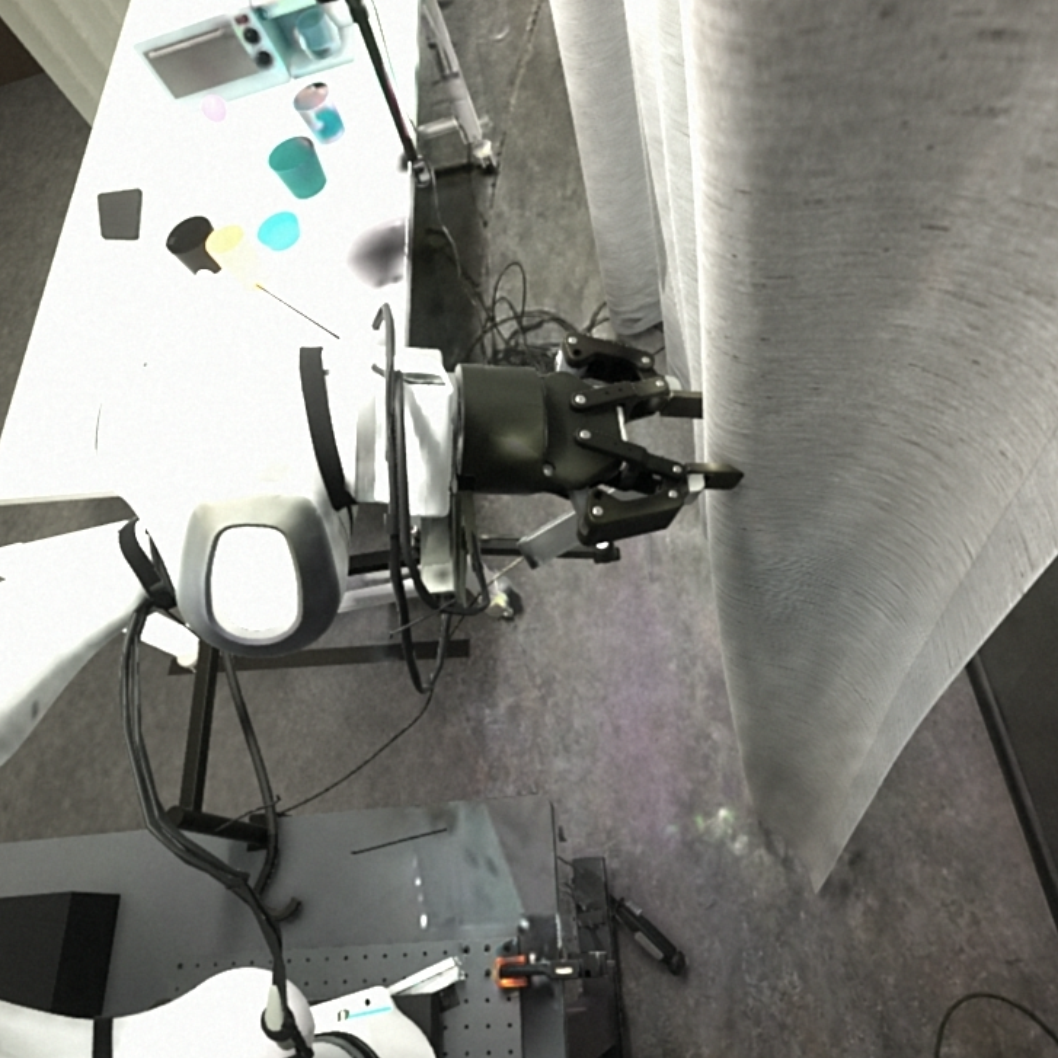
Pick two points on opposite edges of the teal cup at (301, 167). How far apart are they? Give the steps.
True span ≈ 14.2 cm
Edge pixels: (281, 141), (321, 191)
Apparent span = sqrt((321 - 281)^2 + (191 - 141)^2) = 64 px
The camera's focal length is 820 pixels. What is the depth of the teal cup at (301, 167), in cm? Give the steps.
Distance = focal length * true span / apparent span = 820 * 14.2 / 64 = 181.9 cm
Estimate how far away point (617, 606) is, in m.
2.082
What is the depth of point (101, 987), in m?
1.051
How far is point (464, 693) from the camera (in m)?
2.081
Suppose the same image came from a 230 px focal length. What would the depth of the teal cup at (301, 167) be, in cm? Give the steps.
Distance = focal length * true span / apparent span = 230 * 14.2 / 64 = 51.0 cm
